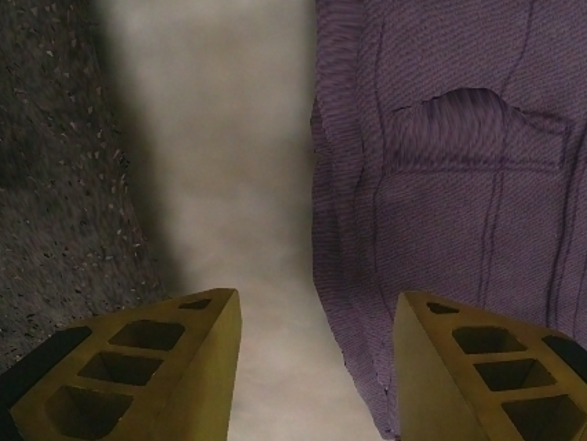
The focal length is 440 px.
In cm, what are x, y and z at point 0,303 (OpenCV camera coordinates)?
(-11.9, 3.6, 14.8)

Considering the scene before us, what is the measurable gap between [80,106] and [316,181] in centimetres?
6.6

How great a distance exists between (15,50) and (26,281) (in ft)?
0.269

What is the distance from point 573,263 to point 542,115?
0.050m

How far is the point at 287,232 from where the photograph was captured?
5.37 inches

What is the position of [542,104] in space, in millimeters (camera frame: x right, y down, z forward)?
(61, -28, 92)

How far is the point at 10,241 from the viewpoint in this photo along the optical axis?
0.123m

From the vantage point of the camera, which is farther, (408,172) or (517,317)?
(517,317)

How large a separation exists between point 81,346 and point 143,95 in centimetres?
8.1

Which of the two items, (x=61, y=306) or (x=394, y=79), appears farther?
(x=61, y=306)

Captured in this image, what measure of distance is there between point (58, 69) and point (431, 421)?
110 millimetres

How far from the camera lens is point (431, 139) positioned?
102 mm

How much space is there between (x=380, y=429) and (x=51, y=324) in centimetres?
14.9

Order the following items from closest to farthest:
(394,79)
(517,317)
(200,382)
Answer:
(200,382), (394,79), (517,317)

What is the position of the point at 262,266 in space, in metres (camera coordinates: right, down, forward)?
(-0.010, 0.016, 0.146)

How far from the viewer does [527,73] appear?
0.291ft

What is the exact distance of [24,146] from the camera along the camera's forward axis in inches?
4.07

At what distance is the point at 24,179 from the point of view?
10.8 cm

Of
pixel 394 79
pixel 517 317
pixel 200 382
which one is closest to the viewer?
pixel 200 382

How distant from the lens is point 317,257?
13.0 centimetres

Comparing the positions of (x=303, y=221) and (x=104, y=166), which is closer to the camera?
(x=104, y=166)

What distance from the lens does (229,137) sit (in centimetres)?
12.2

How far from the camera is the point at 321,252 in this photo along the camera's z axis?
0.129m
